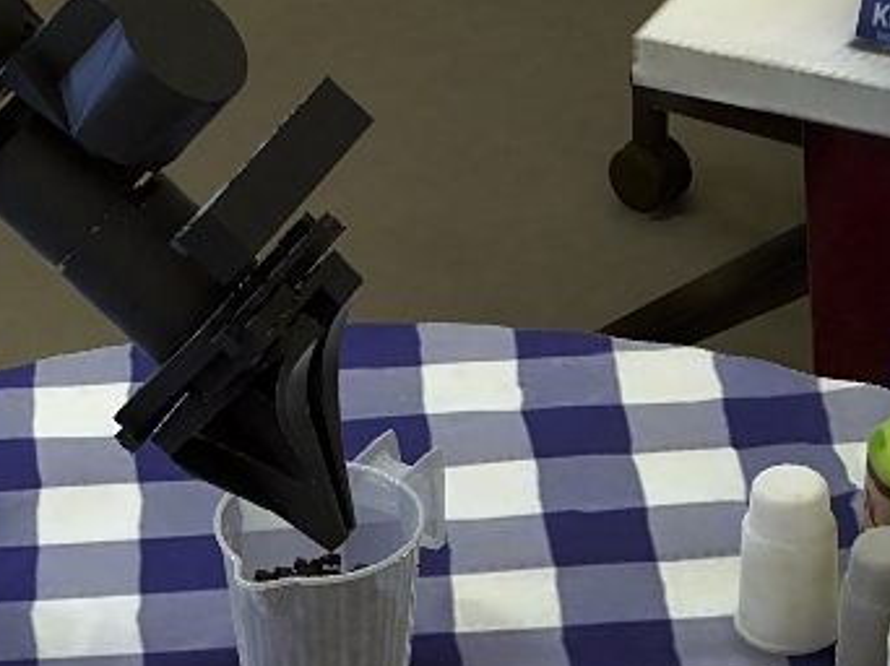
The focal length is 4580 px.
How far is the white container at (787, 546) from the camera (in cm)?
190.0
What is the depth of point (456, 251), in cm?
359.4
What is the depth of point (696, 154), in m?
3.701
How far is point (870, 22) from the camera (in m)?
2.309
